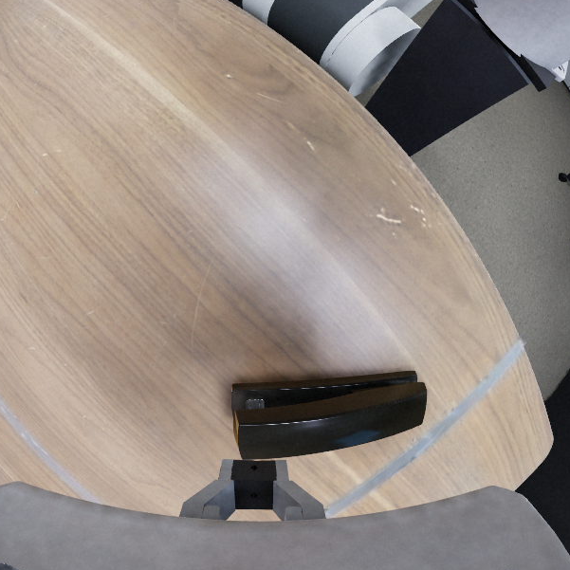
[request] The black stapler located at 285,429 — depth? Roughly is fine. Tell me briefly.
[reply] About 18 centimeters.
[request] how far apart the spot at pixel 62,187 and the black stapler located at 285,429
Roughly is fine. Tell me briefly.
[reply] Looks like 26 centimeters.
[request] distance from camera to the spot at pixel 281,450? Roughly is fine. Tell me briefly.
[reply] Around 18 centimeters.
